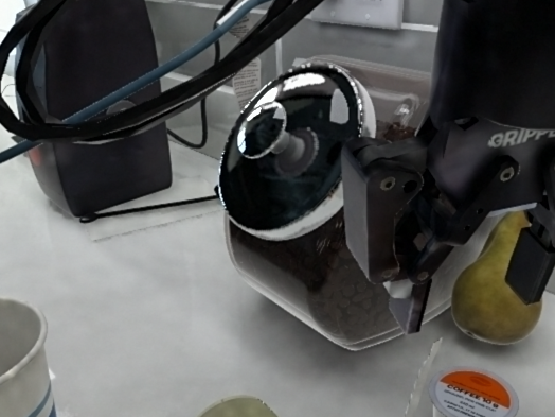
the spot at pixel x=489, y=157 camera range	9 inches
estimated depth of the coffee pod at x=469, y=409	12 inches
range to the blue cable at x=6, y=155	18 inches
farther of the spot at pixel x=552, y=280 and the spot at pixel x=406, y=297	The spot at pixel x=552, y=280
